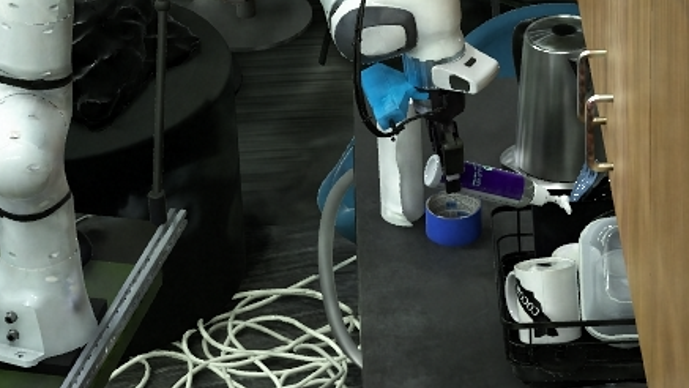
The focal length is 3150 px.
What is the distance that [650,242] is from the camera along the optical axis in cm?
339.1

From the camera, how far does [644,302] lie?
3.500 m

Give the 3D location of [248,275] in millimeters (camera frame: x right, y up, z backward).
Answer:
(-190, -161, -6237)

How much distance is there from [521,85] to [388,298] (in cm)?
42.4

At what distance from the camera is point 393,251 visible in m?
4.698

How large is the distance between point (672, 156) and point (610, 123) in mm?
707

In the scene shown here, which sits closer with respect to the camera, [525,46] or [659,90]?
[659,90]

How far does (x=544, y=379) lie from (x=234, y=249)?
71.12 inches

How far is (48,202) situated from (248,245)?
2.050 m

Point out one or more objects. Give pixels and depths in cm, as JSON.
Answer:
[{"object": "purple bottle", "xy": [486, 186], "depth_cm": 441.6}]

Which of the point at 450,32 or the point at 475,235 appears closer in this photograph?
the point at 450,32

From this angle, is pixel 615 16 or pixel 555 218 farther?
pixel 555 218

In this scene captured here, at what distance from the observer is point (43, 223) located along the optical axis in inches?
170.10

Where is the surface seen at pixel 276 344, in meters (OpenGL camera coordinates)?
(-0.130, -0.288, -6.027)

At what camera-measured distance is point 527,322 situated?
4.346 metres

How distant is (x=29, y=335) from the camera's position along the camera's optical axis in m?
4.409

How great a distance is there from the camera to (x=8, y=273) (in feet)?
14.385

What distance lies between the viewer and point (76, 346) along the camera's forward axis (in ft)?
14.548
